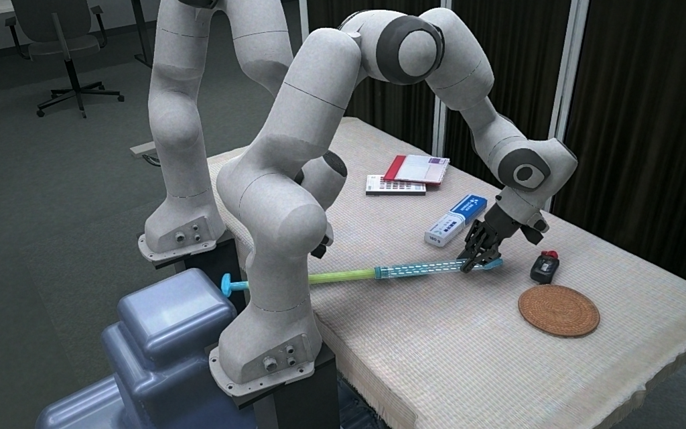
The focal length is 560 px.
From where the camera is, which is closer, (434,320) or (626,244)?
(434,320)

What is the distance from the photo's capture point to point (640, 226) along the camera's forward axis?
185.1cm

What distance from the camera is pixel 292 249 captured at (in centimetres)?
85.8

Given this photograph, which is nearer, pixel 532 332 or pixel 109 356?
pixel 532 332

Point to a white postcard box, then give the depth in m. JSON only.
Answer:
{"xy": [383, 188], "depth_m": 1.616}

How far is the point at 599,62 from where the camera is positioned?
5.506 feet

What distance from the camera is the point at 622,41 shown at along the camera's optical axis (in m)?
1.62

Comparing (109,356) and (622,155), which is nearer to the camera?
(109,356)

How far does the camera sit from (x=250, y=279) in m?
0.99

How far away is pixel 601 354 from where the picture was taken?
107.7 cm

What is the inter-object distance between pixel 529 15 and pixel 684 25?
1.463 ft

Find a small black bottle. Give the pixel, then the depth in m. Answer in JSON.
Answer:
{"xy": [547, 269], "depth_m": 1.252}

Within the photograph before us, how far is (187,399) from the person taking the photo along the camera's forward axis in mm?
1190

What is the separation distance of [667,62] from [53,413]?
1.91 meters

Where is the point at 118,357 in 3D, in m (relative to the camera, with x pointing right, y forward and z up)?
(-0.475, 1.191, -0.303)

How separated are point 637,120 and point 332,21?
1170 millimetres

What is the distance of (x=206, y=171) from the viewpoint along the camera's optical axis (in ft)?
4.52

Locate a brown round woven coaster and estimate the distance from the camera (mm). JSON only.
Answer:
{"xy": [575, 321], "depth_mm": 1144}

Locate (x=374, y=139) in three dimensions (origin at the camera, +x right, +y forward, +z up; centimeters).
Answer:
(10.8, 194.5, 25.9)

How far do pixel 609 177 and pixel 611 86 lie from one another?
0.30 meters
